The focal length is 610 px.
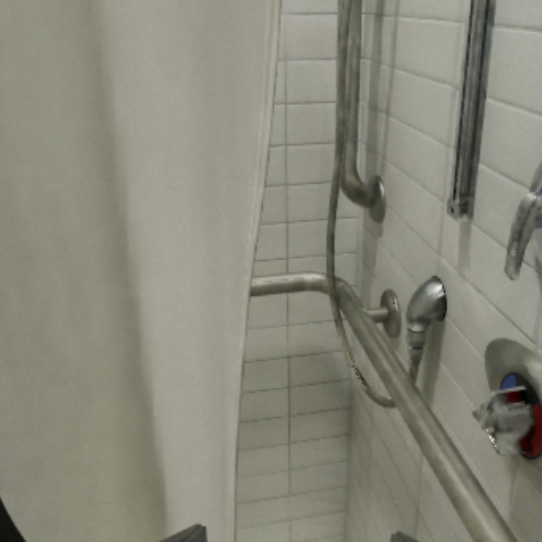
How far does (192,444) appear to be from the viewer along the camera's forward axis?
288mm

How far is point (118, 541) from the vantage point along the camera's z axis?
0.274 m

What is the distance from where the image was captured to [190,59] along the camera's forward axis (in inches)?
8.37

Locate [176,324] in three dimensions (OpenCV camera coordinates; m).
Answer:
(-0.040, 0.021, 0.262)

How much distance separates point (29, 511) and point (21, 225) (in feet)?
0.291

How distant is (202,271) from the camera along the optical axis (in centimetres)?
24.7

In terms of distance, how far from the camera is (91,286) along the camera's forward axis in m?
0.228

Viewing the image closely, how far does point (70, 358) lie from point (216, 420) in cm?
8.0

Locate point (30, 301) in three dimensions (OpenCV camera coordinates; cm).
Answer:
(-7.2, 0.9, 18.9)

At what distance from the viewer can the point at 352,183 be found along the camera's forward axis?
100.6cm

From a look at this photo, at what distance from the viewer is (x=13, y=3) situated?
169 mm

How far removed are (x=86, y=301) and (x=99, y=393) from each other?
0.131 ft

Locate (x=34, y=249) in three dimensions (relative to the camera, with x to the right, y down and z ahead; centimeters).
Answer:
(-7.2, -0.7, 18.9)

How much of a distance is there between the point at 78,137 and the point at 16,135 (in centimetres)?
3.4

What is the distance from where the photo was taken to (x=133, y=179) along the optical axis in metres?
0.233

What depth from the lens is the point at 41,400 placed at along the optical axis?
19.9cm
